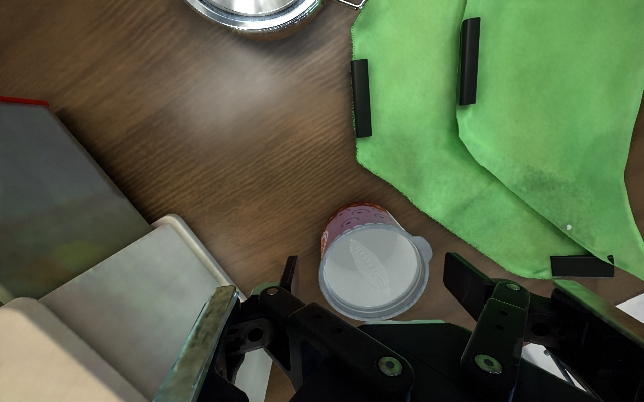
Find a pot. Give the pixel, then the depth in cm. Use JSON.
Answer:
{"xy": [266, 37], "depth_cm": 14.8}

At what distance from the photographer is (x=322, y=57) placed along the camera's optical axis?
0.530 ft

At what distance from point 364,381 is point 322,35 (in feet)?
0.593

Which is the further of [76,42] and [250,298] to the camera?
[76,42]

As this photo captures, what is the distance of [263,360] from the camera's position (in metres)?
0.201

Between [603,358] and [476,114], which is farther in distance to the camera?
[476,114]

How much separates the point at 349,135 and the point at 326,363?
0.142 metres

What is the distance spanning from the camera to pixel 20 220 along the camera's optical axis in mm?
117

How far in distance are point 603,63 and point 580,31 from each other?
2.8 cm

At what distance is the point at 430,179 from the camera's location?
0.601 feet

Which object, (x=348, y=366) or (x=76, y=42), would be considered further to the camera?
(x=76, y=42)

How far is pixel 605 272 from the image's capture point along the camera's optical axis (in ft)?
0.613

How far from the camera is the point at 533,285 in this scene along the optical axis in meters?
0.212

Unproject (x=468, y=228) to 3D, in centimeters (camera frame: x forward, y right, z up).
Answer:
(19.5, 11.7, -2.2)

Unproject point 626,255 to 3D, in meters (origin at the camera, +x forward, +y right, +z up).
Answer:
(0.181, 0.225, -0.040)

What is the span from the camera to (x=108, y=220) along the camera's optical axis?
6.13 inches

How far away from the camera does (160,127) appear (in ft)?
0.569

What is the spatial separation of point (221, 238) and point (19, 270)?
0.342 feet
